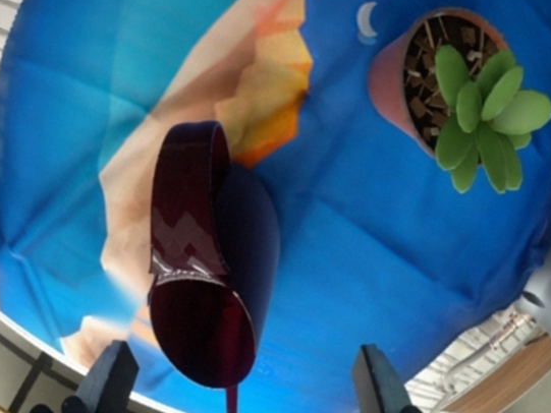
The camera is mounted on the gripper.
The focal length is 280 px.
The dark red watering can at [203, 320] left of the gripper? yes
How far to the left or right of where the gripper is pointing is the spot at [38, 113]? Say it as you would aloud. left by twenty-four centimetres
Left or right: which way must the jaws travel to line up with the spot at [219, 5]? left
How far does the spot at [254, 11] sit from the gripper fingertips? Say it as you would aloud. twenty-four centimetres
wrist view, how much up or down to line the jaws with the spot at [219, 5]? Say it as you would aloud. up by eighteen centimetres
